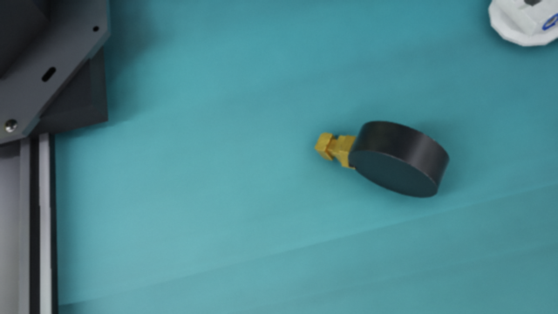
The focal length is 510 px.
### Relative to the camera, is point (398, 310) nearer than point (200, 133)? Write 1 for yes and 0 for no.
1

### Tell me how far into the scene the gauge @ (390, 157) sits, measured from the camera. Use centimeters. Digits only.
25.1

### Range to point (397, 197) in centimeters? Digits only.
29.3

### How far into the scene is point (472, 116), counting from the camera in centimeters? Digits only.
30.5

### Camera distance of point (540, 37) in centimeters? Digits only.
30.8

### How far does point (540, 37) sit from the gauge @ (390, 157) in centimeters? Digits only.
13.8

